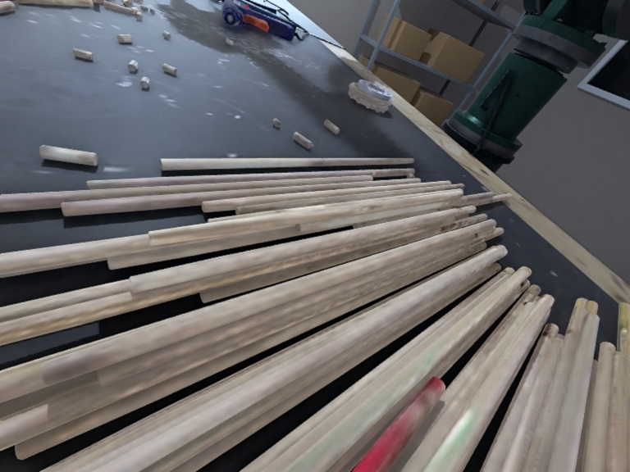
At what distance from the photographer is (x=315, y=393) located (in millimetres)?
73

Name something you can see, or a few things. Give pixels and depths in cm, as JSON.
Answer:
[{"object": "wooden stick", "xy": [11, 327], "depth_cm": 5.4}]

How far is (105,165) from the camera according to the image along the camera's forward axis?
0.106 m

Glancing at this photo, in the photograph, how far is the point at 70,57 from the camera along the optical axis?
0.156 meters

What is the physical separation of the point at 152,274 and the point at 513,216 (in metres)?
0.264

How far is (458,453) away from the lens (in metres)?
0.063

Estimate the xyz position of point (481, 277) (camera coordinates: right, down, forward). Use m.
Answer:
(0.083, 0.021, 0.133)

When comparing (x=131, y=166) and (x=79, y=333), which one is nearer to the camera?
(x=79, y=333)

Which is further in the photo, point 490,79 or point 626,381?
point 490,79

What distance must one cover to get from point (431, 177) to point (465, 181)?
47mm

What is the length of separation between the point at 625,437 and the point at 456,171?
0.718ft

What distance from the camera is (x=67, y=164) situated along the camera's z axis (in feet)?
0.327

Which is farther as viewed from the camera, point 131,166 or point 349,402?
point 131,166

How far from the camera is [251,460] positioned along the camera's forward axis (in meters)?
0.059

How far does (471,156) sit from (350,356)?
336 millimetres

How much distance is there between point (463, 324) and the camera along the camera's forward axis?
0.094 metres

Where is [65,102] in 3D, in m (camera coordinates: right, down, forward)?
(-0.117, -0.062, 0.125)

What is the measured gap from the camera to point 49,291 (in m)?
0.069
